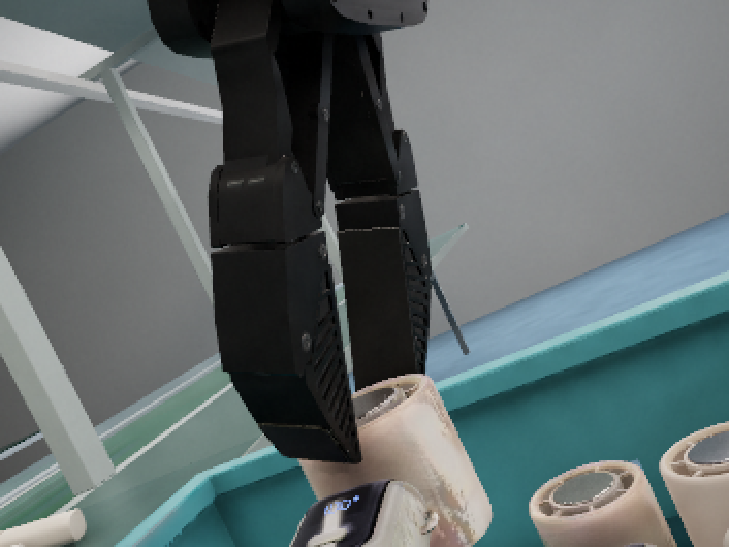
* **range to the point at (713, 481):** 12.4 inches
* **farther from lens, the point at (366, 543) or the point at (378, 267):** the point at (378, 267)
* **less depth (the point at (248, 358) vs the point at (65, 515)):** the point at (248, 358)
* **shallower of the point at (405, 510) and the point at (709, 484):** the point at (405, 510)
